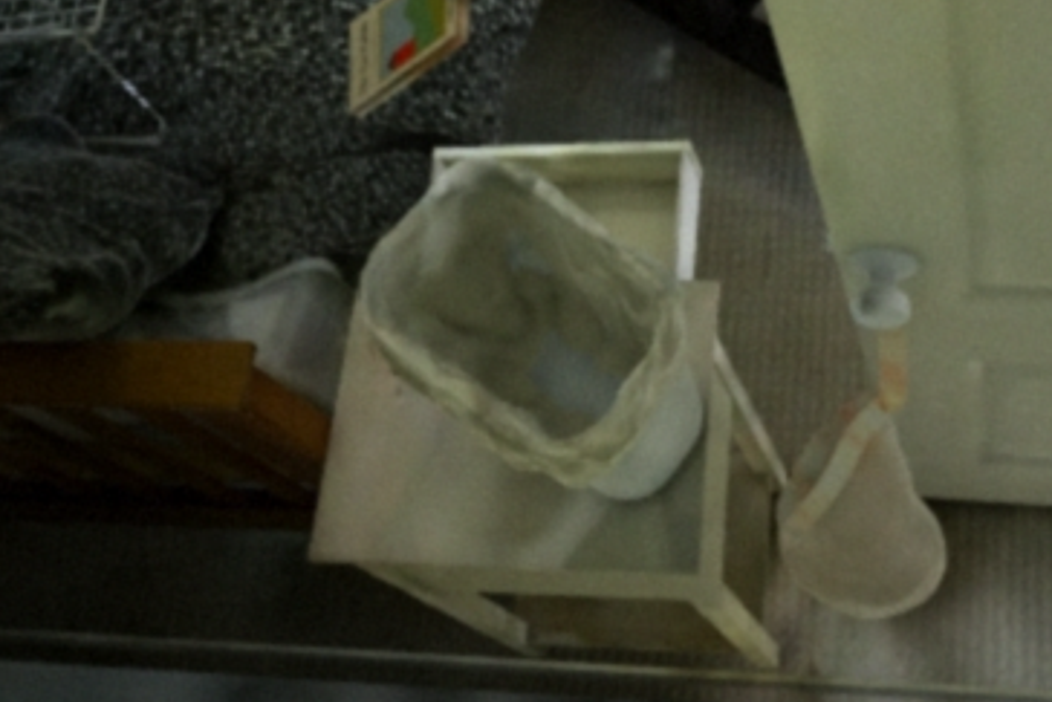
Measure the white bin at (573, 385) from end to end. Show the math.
True span ≈ 34.9 cm
Edges: (396, 225), (693, 441)
Span in pixels = √((693 − 396)² + (441 − 225)²) = 367 px
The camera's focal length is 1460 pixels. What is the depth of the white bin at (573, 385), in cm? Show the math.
Distance = focal length × true span / span in pixels = 1460 × 34.9 / 367 = 138.8 cm
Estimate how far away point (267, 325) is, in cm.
157.0
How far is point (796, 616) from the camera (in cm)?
201.1
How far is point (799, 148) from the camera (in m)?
2.330
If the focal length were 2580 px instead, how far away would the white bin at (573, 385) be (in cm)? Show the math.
Distance = focal length × true span / span in pixels = 2580 × 34.9 / 367 = 245.3 cm
